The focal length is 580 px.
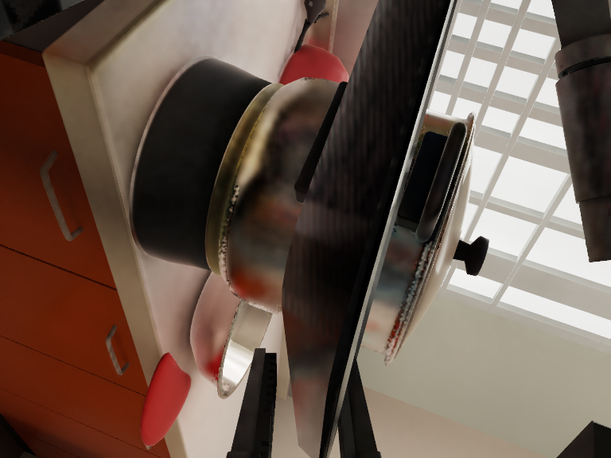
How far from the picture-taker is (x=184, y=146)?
1.914ft

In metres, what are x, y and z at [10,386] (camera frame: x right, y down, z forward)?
(-0.712, 0.380, 1.404)

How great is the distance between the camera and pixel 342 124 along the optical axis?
12.4 centimetres

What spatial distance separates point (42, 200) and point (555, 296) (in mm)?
1292

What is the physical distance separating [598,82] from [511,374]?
5.206ft

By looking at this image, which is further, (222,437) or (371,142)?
(222,437)

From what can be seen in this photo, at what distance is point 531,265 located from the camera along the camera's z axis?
1.48m

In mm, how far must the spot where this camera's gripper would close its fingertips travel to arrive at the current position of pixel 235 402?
1389

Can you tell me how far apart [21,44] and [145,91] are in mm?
121

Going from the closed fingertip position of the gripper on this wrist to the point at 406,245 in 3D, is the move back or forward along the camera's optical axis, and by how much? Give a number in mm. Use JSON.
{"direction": "forward", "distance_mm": 329}

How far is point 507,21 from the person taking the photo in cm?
105.6

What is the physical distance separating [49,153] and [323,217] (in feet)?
1.94

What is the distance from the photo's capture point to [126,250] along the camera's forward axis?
2.182 ft

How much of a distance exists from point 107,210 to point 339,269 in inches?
21.76

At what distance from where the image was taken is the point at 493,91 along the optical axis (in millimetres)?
1164

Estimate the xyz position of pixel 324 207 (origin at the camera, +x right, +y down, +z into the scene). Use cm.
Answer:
(0.4, -0.4, 11.3)

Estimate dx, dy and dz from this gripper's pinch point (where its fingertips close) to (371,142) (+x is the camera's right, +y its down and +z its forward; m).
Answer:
(0.014, -0.064, -0.081)

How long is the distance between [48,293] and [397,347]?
59.8cm

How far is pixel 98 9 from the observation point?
0.52 metres

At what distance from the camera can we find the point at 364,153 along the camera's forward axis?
116mm

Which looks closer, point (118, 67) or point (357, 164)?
point (357, 164)

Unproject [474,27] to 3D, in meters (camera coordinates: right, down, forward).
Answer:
(0.316, -0.376, 1.084)

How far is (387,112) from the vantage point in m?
0.12

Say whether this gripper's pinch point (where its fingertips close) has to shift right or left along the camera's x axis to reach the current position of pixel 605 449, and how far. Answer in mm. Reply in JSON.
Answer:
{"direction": "right", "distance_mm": 137}

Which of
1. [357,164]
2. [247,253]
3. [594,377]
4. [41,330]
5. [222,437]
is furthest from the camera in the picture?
[594,377]

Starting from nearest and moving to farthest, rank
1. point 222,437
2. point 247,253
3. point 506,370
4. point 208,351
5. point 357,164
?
point 357,164 → point 247,253 → point 208,351 → point 222,437 → point 506,370

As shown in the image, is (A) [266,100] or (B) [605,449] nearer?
(B) [605,449]
